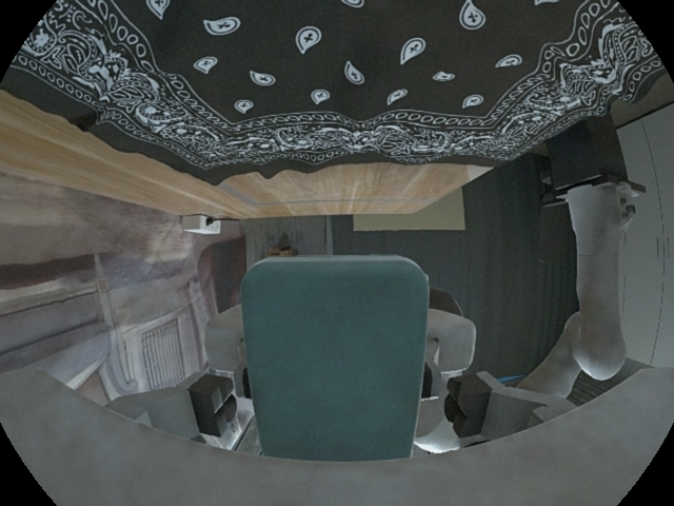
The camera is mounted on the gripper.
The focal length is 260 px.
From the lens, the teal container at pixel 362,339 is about 9 cm away.
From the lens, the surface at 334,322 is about 9 cm away.
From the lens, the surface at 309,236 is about 205 cm away.
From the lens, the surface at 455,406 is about 7 cm away.
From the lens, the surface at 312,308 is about 9 cm away.
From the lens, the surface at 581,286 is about 37 cm away.
